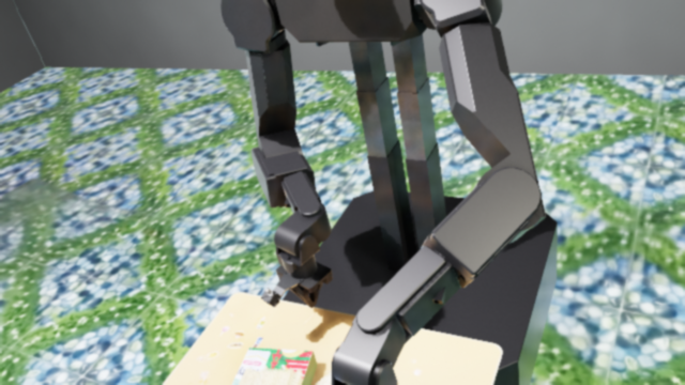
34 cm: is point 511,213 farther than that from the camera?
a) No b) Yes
b) Yes

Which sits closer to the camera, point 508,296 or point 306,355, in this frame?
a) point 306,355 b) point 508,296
a) point 306,355

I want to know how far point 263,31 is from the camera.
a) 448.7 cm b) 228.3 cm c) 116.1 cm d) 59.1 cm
c) 116.1 cm

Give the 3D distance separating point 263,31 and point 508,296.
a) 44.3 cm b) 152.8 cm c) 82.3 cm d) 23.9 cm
c) 82.3 cm

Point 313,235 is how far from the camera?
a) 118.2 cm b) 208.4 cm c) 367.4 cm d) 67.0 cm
a) 118.2 cm

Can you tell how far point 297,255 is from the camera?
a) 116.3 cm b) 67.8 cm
a) 116.3 cm

